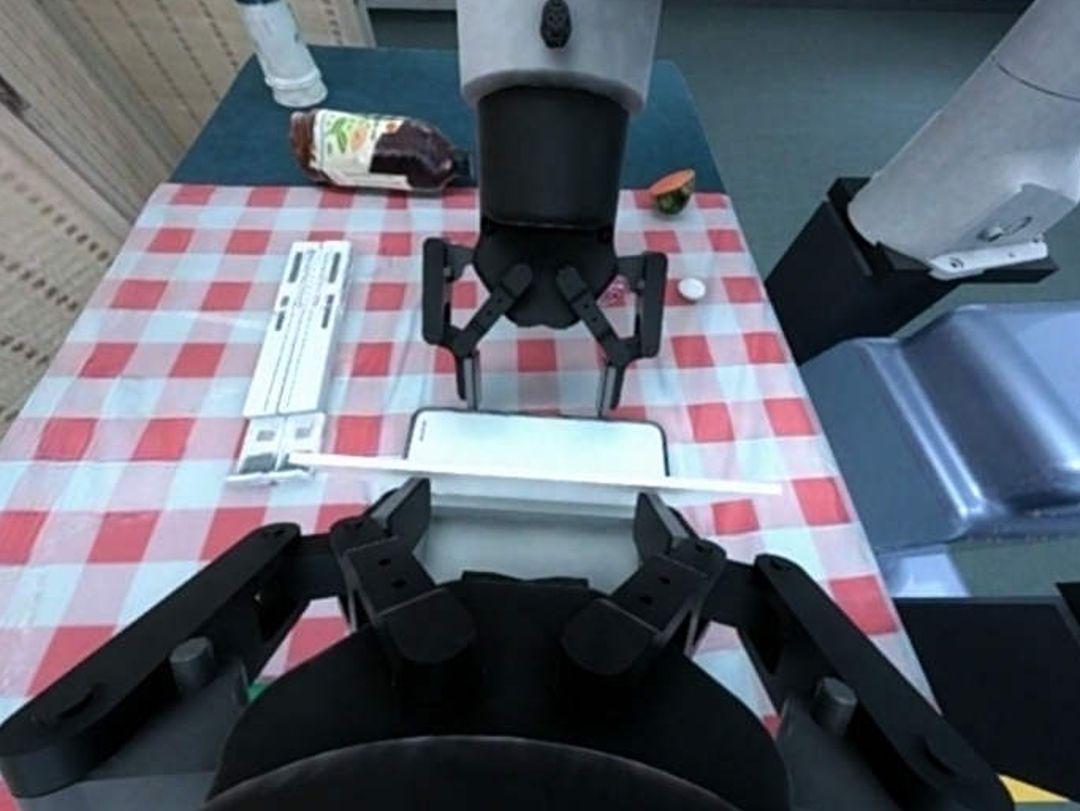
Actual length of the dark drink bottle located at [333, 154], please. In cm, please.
18.0 centimetres
